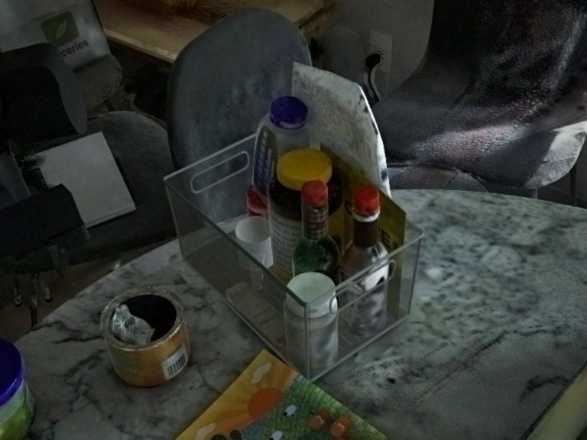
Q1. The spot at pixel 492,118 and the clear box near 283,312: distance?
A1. roughly 105.2 cm

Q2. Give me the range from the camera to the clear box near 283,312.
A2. roughly 70.7 cm

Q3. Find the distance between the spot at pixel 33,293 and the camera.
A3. roughly 138.3 cm

